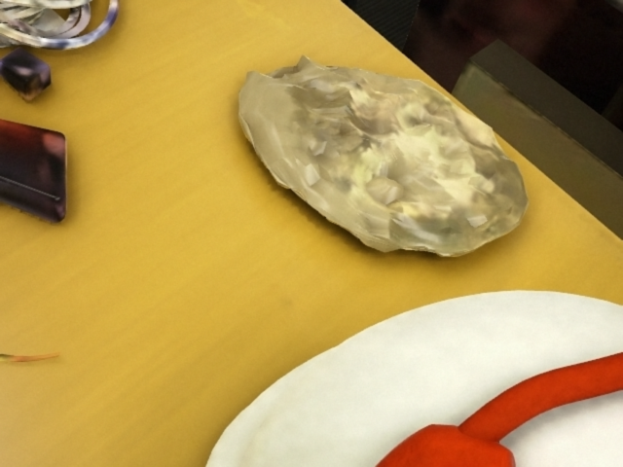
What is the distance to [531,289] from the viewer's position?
1.467 ft

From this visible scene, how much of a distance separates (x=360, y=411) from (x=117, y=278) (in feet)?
0.734

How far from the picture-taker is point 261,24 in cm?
53.9

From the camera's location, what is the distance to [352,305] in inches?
16.50

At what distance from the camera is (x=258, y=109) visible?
462 millimetres

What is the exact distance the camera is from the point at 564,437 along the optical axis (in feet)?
0.565

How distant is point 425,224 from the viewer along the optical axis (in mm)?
433

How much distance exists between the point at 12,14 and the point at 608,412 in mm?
425

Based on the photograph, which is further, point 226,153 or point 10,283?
point 226,153

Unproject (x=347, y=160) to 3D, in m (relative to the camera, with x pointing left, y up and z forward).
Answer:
(-0.020, 0.042, 0.447)

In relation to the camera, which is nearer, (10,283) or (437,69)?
(10,283)

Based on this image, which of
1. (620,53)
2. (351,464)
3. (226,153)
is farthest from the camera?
(620,53)

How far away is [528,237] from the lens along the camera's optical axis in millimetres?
470

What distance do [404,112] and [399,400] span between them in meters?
0.312

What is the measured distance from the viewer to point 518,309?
21.4cm

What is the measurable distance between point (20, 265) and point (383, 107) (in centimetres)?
22.7

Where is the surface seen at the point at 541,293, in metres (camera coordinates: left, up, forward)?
(-0.067, -0.018, 0.230)

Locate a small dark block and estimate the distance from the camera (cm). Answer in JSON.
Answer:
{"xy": [16, 71], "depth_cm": 45.1}
